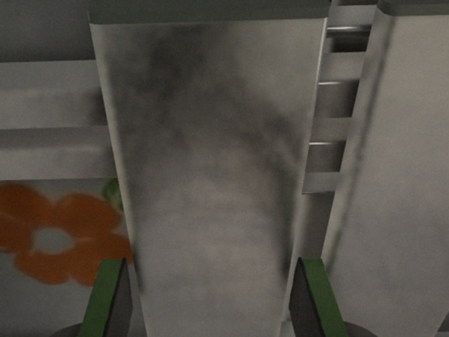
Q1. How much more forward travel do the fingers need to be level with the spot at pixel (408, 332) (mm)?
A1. 5 millimetres

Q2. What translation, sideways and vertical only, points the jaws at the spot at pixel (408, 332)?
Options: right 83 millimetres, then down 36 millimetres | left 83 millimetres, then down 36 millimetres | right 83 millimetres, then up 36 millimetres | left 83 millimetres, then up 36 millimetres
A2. right 83 millimetres, then down 36 millimetres

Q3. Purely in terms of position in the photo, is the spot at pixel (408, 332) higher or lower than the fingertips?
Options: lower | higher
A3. lower

